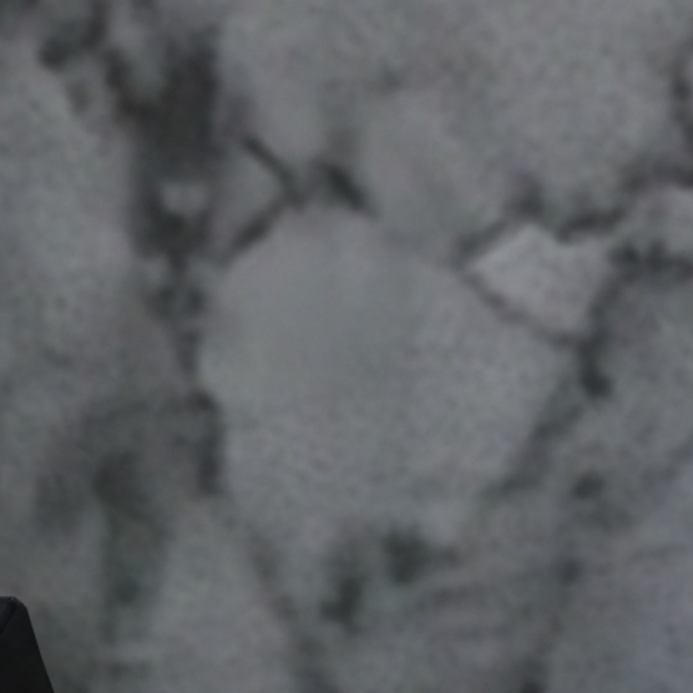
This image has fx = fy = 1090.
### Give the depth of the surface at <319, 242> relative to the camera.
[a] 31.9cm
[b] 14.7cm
[b] 14.7cm

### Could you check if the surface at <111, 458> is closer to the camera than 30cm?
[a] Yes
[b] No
[a] Yes

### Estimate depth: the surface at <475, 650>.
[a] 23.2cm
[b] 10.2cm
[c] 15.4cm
[c] 15.4cm

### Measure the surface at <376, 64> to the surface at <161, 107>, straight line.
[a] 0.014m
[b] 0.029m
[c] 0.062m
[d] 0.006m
[b] 0.029m

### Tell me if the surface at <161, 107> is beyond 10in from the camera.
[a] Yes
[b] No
[b] No

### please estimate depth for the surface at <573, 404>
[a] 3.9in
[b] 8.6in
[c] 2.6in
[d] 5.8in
[d] 5.8in

